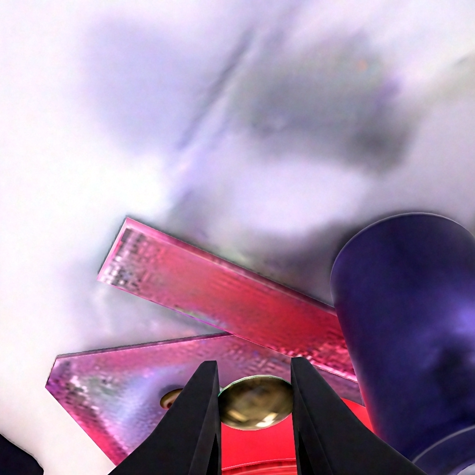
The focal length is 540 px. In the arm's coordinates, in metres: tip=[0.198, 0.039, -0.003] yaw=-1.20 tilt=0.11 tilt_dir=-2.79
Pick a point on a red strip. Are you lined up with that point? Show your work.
Red strip: at (317, 334)
Going straight down, the gripper lands at: (245, 181)
Offset right in the image ≈ 0.027 m
Offset up in the image ≈ -0.072 m
Image right, in the arm's axes = (cos(yaw), sin(yaw)) = (cos(-1.20), sin(-1.20)) = (0.362, -0.932)
Image up, in the arm's axes = (-sin(yaw), cos(yaw)) = (0.932, 0.362)
Move = offset right × image right + offset up × image up = 0.027 × (0.362, -0.932) + (-0.072) × (0.932, 0.362) = (-0.057, -0.051) m
Target = tip + move = (0.198, 0.039) + (-0.057, -0.051) = (0.141, -0.012) m
Distance to move = √((-0.057)² + (-0.051)²) = 0.076 m
Lined up (within 0.02 m)? 0.076 ≥ 0.02, so no
